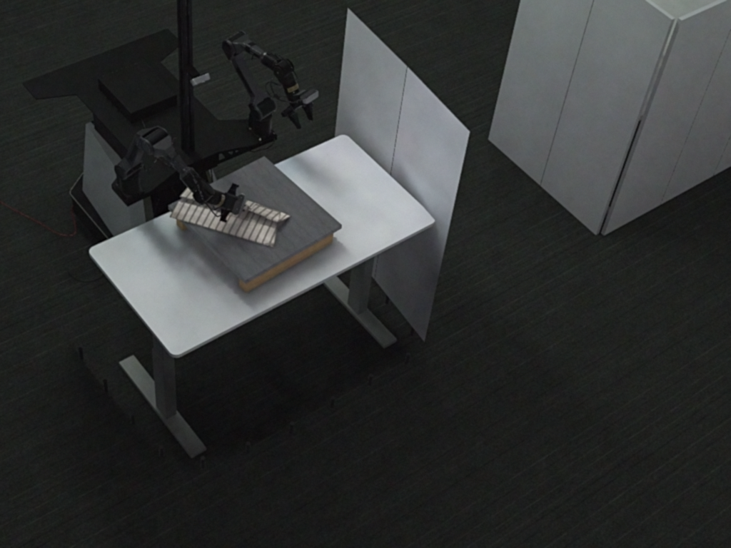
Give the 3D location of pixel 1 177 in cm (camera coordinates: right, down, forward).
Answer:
(-172.4, -45.8, 548.4)

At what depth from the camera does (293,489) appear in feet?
14.823

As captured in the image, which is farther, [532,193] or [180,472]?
[532,193]

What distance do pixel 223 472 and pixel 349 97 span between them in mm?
1599

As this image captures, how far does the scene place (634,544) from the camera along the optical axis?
4.498m

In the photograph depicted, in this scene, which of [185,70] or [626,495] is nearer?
[185,70]

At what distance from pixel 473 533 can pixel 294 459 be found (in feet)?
2.495

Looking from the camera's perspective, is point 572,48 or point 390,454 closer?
point 390,454

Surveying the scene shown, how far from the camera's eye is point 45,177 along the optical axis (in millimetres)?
5512

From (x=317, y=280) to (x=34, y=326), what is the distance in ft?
4.611

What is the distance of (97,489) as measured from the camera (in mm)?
4437

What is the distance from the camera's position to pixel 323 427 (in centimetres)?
472.1

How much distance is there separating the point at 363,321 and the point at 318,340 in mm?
220

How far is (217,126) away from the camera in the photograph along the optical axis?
4711 millimetres

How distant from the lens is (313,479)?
455.6cm

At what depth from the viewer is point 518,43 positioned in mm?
5490

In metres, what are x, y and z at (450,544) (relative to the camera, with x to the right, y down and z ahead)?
(0.326, 1.031, 4.425)
